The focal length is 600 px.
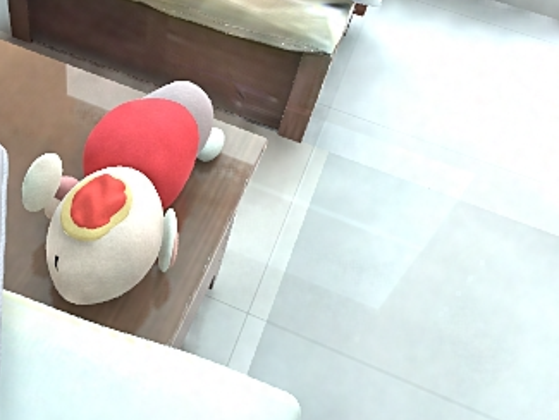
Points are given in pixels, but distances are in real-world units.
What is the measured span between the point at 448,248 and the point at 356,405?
0.534 metres

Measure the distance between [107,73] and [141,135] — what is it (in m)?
1.082

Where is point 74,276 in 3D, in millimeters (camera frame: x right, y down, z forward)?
(-261, 84, 734)

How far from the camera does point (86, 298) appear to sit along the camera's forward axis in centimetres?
75.6

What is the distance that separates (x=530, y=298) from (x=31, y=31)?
5.209 ft

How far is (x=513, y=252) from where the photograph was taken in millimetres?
1718

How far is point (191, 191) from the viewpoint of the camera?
97.6cm

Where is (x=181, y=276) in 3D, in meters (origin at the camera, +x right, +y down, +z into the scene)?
(-0.147, 0.096, 0.873)

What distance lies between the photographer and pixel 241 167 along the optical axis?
1035mm

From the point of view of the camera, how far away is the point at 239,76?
1678 millimetres

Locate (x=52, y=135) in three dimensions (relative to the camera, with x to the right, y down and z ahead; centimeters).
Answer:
(-39.1, -12.9, 98.0)

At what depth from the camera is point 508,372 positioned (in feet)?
4.854

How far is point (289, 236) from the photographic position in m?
1.570

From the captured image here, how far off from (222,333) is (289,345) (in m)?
0.152

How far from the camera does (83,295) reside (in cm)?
75.0

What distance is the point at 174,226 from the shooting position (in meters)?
0.798
